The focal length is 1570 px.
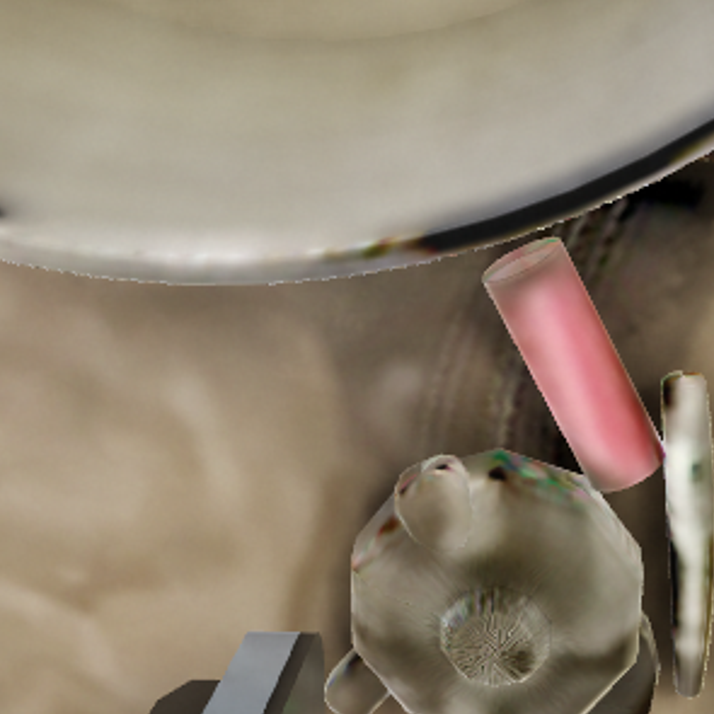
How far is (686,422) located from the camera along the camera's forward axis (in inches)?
6.55

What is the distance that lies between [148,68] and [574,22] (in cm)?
4.1

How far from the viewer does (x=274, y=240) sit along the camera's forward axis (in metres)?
0.119

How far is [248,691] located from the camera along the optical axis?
0.136m

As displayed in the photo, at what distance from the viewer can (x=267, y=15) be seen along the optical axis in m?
0.161

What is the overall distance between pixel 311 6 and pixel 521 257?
0.108 feet

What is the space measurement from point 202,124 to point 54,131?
0.045 feet

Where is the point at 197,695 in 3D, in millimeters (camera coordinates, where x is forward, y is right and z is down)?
(146, -15, 31)

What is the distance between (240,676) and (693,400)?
0.058 meters

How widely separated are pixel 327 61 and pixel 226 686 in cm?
6.2

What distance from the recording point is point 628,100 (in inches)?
4.83

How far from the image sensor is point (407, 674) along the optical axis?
0.175 metres

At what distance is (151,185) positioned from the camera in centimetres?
13.0

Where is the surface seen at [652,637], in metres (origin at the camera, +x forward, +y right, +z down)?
(0.180, 0.035, 0.033)

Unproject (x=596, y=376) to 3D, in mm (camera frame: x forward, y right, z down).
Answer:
(164, 25, 2)

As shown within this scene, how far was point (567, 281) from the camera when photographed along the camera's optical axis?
0.531 ft

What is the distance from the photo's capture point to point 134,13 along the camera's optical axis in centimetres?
16.1
